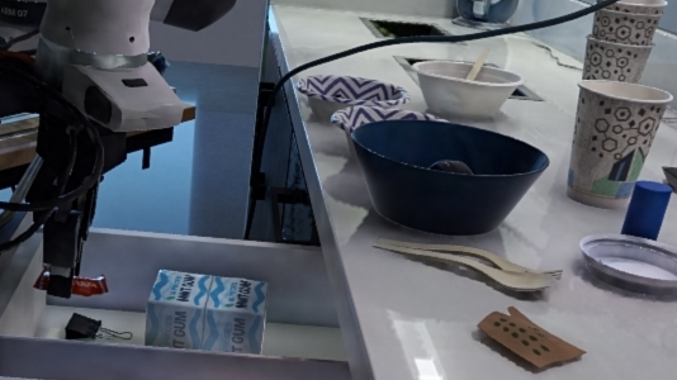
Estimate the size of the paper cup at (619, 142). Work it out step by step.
Real size ~ 13.4 cm
Opposite edges: (612, 208), (626, 82)
Apparent size = sqrt((626 - 612)**2 + (208 - 82)**2) = 127 px
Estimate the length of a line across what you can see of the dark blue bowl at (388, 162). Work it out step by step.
Real size ~ 14.4 cm
Opposite edges: (360, 166), (528, 190)
Apparent size = sqrt((528 - 360)**2 + (190 - 166)**2) = 170 px
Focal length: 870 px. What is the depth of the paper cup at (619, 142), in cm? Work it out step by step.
Depth = focal length * real size / apparent size = 870 * 13.4 / 127 = 91.8 cm
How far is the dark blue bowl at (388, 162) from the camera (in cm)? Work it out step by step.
Depth = focal length * real size / apparent size = 870 * 14.4 / 170 = 73.7 cm
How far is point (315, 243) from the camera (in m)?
0.926
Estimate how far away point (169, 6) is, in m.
0.745
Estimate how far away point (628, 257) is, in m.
0.747
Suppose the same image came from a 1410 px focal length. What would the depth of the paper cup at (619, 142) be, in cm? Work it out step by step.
Depth = focal length * real size / apparent size = 1410 * 13.4 / 127 = 148.8 cm
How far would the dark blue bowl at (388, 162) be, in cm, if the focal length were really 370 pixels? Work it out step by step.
Depth = focal length * real size / apparent size = 370 * 14.4 / 170 = 31.3 cm
